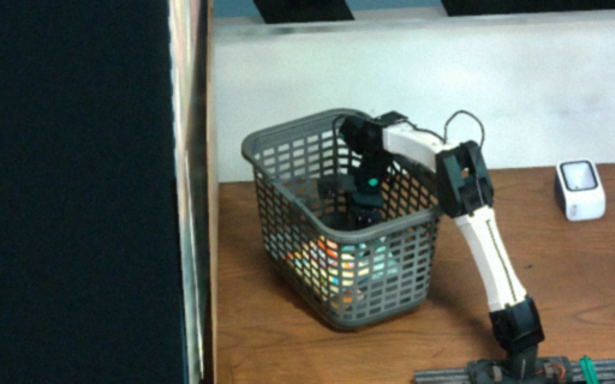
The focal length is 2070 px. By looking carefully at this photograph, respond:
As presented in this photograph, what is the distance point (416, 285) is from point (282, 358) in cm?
30.9

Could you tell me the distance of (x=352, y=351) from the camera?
412.5 centimetres

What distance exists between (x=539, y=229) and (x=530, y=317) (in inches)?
21.68

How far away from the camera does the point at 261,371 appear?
13.356 feet

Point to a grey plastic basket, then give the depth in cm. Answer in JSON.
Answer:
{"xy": [408, 295], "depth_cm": 417.2}

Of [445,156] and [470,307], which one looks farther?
[470,307]

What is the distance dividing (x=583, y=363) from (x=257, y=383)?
63.7cm

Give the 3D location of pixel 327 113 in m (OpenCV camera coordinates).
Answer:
(0.042, -0.165, 4.350)

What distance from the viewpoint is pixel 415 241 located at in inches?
160.98

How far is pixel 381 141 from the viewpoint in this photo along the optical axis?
4092mm

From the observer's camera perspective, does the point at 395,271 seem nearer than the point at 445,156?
No

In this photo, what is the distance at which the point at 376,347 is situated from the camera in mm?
4134

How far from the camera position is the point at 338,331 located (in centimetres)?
417.8

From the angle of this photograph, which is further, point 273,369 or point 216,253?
point 216,253

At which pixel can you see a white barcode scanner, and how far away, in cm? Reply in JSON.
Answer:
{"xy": [577, 184], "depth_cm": 455.1}

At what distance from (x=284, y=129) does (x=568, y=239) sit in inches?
26.38

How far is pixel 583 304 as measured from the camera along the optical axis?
4254 millimetres

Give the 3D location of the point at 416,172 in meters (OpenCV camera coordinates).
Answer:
(0.220, -0.040, 4.196)

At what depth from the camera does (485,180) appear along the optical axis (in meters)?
3.968
